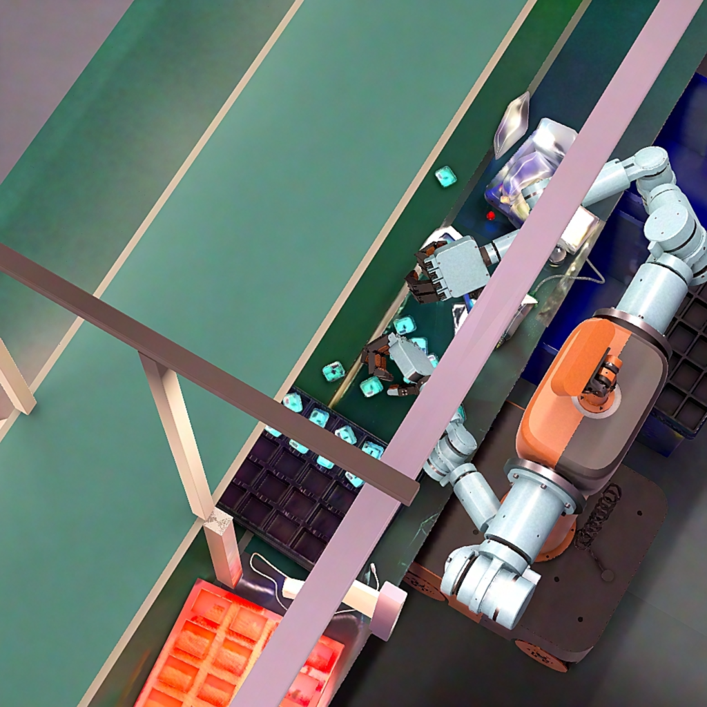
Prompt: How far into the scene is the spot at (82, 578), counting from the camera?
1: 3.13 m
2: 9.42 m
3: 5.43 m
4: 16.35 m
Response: 1: 3.13 m

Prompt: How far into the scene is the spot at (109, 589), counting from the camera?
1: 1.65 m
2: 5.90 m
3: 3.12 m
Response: 3: 3.12 m

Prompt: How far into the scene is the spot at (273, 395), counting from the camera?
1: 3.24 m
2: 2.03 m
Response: 1: 3.24 m

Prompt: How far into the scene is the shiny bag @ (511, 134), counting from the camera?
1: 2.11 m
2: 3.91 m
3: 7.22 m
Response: 2: 3.91 m

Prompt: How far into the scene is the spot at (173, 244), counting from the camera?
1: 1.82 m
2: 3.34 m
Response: 2: 3.34 m

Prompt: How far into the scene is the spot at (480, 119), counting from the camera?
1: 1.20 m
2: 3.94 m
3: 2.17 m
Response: 2: 3.94 m

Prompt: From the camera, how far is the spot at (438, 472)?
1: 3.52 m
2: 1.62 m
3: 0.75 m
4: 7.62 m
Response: 1: 3.52 m

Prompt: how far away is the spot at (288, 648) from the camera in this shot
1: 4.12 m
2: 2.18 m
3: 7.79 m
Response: 2: 2.18 m

